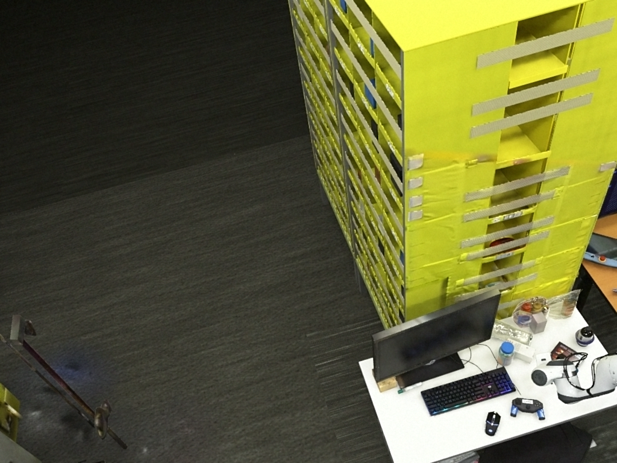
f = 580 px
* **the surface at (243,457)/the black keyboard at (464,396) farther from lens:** The surface at (243,457)
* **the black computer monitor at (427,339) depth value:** 2.66 m
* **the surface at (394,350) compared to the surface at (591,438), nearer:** The surface at (394,350)
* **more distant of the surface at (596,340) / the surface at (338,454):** The surface at (338,454)
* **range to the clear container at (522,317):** 2.96 m
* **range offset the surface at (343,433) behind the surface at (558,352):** 0.65 m
